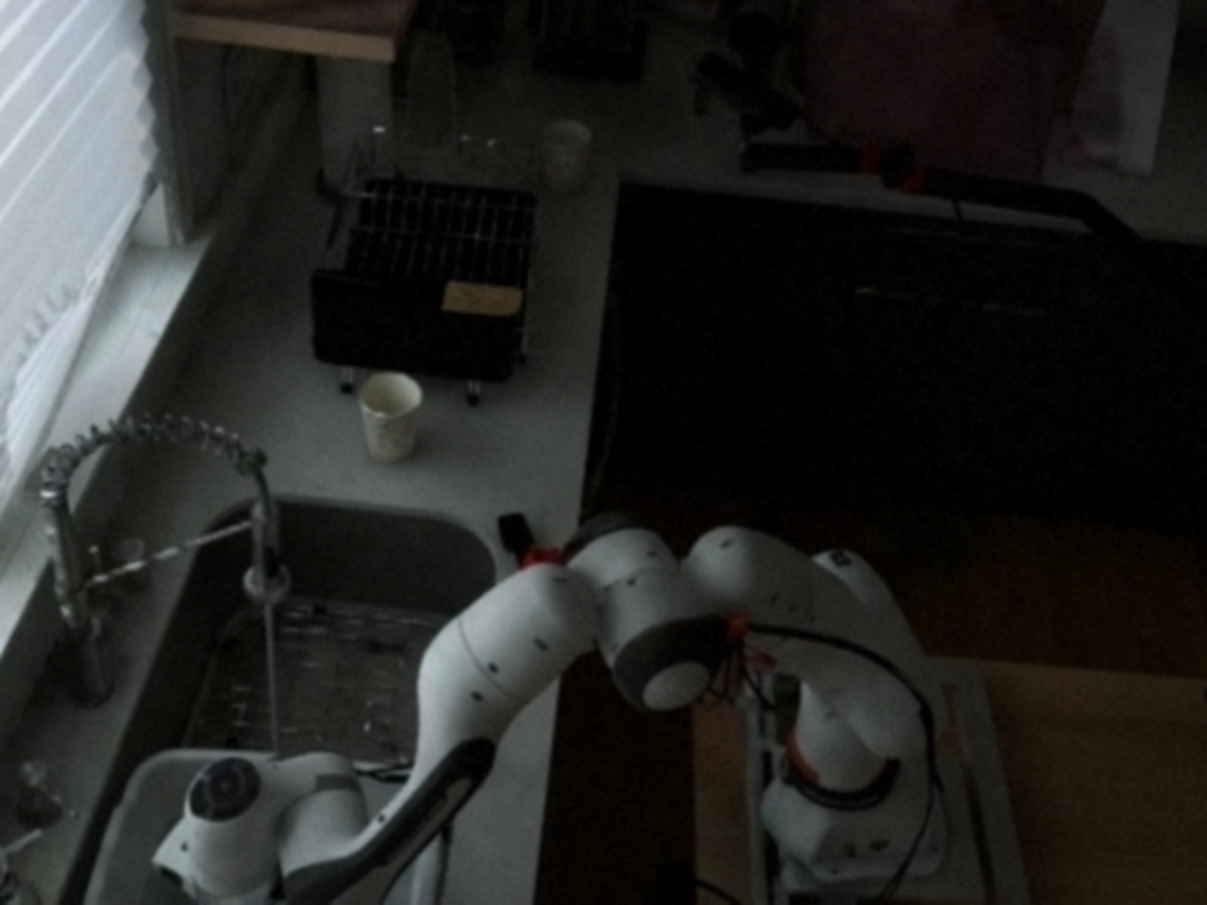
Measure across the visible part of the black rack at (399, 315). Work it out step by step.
Real size ≈ 29.7 cm
Opposite edges: (311, 305), (517, 329)
Size in pixels = √((517 − 311)² + (329 − 305)²) = 207 px
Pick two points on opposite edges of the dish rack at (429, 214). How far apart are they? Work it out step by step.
Real size ≈ 34.1 cm
Opposite edges: (322, 256), (532, 277)
Size in pixels = √((532 − 322)² + (277 − 256)²) = 211 px
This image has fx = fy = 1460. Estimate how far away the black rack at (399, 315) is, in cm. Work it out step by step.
Depth = focal length × real size ÷ size in pixels = 1460 × 29.7 ÷ 207 = 209.5 cm
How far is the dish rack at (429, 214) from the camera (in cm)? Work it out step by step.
Depth = focal length × real size ÷ size in pixels = 1460 × 34.1 ÷ 211 = 236.0 cm
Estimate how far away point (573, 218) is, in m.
2.584
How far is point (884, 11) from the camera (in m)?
2.617
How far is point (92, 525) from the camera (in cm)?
189.9
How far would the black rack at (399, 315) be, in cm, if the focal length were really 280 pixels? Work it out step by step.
Depth = focal length × real size ÷ size in pixels = 280 × 29.7 ÷ 207 = 40.2 cm
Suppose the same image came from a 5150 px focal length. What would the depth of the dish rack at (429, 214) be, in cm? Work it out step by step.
Depth = focal length × real size ÷ size in pixels = 5150 × 34.1 ÷ 211 = 832.3 cm
